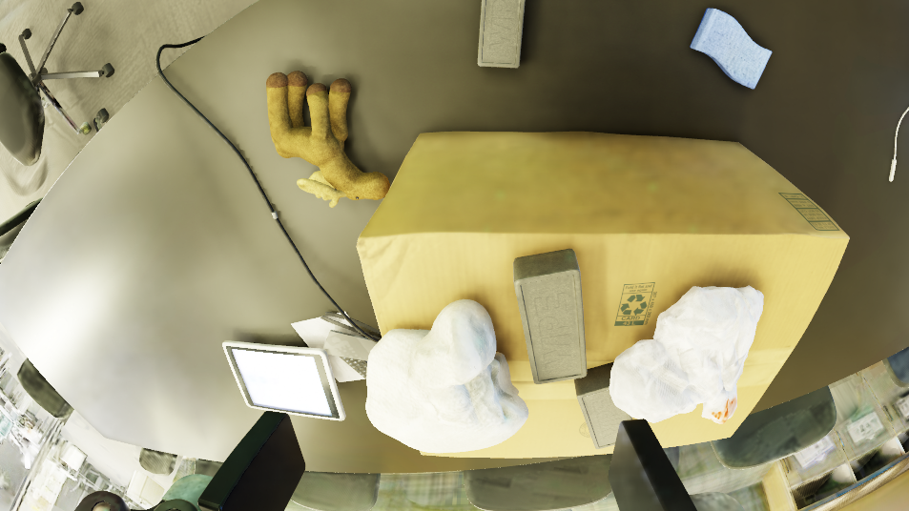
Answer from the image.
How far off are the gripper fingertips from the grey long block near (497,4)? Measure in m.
0.441
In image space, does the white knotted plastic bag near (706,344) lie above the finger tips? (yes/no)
Yes.
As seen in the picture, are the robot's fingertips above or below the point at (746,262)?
Below.
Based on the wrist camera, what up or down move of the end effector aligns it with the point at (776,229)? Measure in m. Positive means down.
-0.016
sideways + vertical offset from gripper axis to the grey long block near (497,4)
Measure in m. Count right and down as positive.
0.020, -0.243
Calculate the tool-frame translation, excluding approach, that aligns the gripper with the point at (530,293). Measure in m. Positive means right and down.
0.041, 0.034
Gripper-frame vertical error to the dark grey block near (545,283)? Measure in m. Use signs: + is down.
0.025
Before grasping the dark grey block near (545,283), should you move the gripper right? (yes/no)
Yes.
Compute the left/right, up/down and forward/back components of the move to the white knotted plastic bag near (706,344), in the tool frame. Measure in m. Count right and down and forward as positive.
0.190, 0.077, 0.173
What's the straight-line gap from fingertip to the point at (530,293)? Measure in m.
0.196
